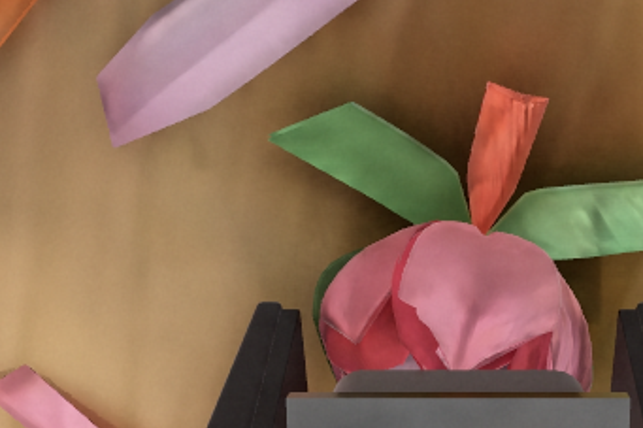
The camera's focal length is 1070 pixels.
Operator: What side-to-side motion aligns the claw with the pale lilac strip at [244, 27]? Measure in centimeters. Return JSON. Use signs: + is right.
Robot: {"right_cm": -3.6}
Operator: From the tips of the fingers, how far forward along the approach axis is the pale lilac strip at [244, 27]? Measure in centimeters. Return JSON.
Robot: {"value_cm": 2.8}
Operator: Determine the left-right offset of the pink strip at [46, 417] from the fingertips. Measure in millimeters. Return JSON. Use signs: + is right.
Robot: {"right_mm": -83}
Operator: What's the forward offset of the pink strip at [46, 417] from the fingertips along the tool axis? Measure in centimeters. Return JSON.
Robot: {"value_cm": 2.0}
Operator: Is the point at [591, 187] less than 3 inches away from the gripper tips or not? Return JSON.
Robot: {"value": true}
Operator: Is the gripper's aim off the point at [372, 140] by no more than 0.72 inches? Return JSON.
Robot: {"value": false}
